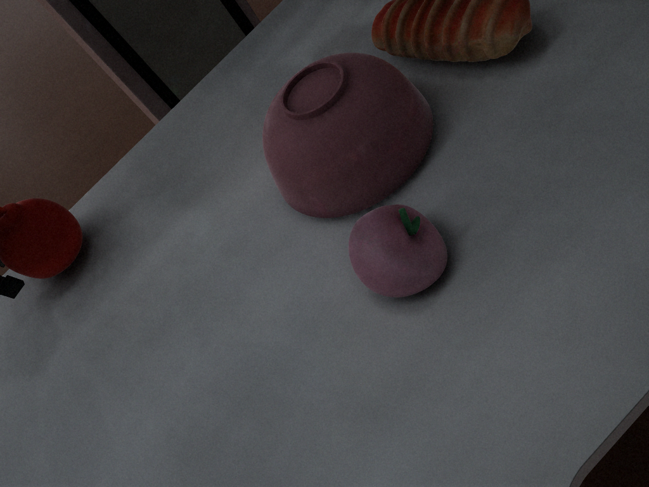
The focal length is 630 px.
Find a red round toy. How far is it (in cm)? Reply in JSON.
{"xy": [40, 237], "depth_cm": 61.0}
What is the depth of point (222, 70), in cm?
71.9
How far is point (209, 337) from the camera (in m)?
0.51
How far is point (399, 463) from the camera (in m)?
0.38
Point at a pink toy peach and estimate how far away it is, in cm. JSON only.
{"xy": [393, 257], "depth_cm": 41.2}
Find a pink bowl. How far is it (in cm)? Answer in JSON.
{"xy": [341, 101], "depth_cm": 47.7}
